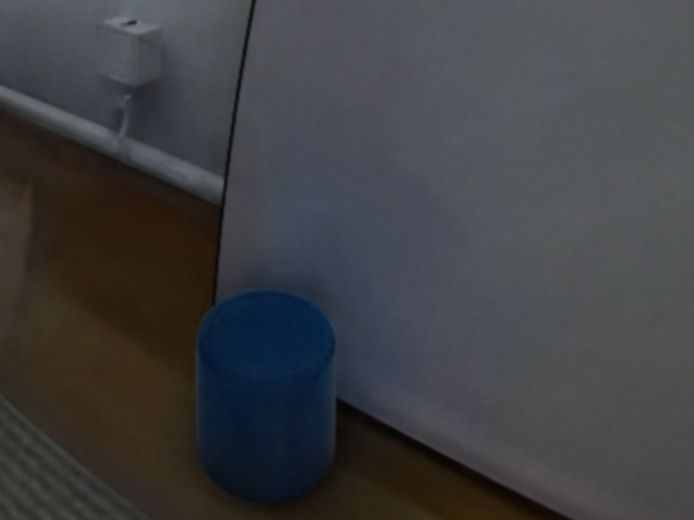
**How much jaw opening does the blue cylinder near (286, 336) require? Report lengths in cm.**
6.3cm

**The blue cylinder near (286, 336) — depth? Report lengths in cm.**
24.8cm

